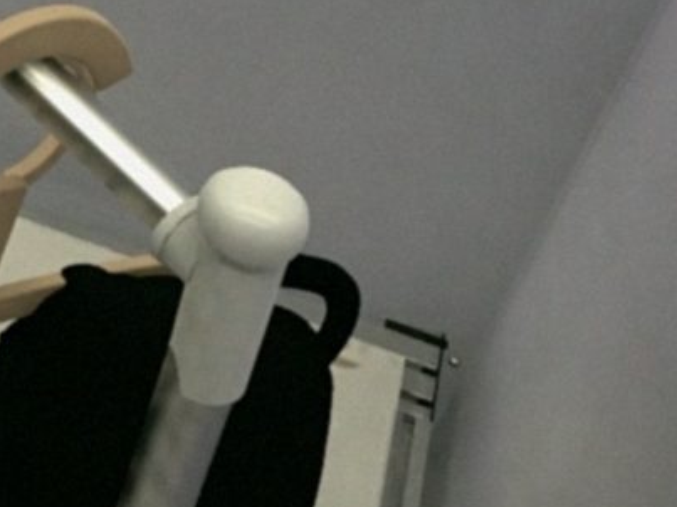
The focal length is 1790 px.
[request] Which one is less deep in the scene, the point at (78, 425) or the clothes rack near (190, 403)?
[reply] the clothes rack near (190, 403)
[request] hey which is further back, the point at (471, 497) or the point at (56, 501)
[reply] the point at (471, 497)
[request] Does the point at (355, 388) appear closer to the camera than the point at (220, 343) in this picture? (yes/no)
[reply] no
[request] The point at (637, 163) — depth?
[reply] about 93.4 centimeters
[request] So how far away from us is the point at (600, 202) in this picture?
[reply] about 98.6 centimeters
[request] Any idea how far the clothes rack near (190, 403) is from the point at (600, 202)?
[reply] about 51.7 centimeters
